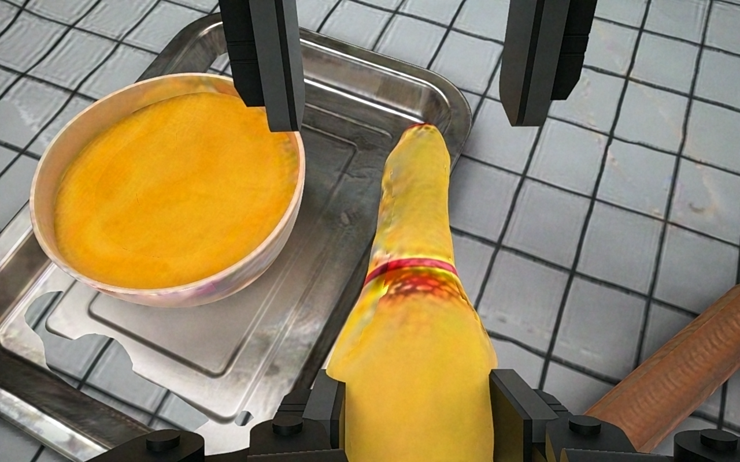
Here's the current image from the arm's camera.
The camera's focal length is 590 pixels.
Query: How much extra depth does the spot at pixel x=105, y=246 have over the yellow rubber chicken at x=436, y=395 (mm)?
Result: 130 millimetres.
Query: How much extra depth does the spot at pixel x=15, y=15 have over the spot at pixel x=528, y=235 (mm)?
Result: 82 millimetres.
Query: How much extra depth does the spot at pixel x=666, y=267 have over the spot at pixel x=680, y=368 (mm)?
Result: 50 millimetres.
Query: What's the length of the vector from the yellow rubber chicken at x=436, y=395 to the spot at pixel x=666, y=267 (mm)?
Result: 222 millimetres.
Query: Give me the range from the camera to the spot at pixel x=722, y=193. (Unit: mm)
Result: 319 millimetres.
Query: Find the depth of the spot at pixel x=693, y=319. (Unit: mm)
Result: 283 millimetres.
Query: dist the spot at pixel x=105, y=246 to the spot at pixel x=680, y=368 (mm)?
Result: 246 millimetres.
